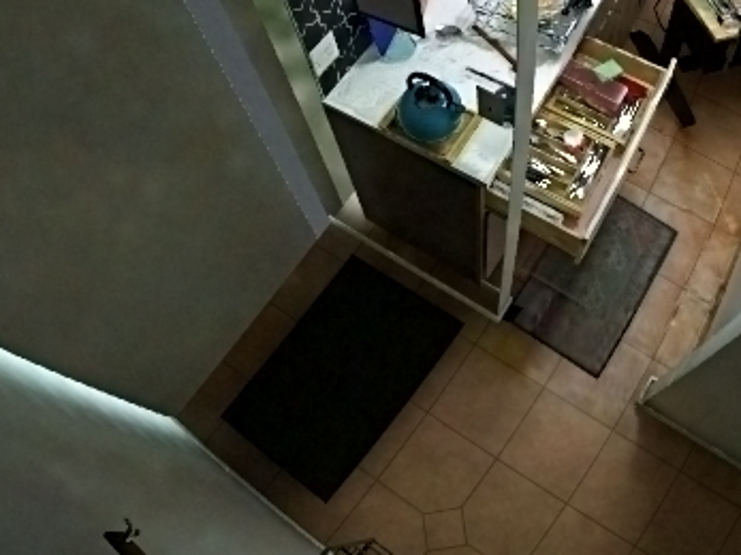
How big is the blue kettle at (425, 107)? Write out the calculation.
Physical size ≈ 20.0 cm
Edges: (399, 99), (461, 119)
Size in pixels = sqrt((461 - 399)^2 + (119 - 99)^2) = 65 px
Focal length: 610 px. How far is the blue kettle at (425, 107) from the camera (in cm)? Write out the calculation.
Distance from the camera = focal length * physical size / size in pixels = 610 * 20.0 / 65 = 187.7 cm
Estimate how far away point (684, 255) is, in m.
2.32
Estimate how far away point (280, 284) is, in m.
2.81
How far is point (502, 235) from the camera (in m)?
2.34
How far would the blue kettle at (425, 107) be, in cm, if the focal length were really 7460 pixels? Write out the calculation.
Distance from the camera = focal length * physical size / size in pixels = 7460 * 20.0 / 65 = 2295.4 cm
